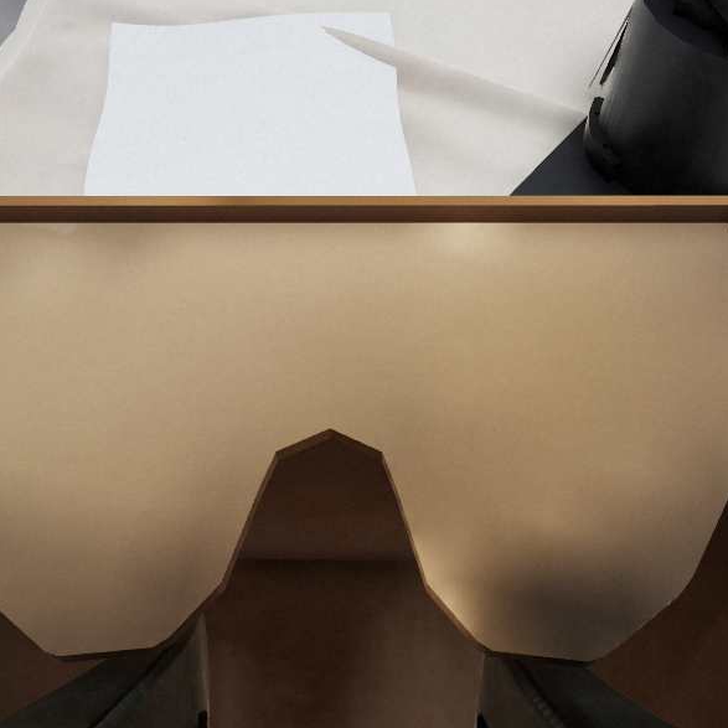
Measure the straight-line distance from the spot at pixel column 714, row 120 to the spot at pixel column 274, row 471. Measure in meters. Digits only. 0.171
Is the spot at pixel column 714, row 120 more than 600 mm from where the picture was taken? no
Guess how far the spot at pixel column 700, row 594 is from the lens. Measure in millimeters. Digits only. 115
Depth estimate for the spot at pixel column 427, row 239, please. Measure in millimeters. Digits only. 101
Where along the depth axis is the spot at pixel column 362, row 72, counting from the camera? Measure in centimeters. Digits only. 32.5
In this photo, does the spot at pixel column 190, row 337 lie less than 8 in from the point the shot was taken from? yes
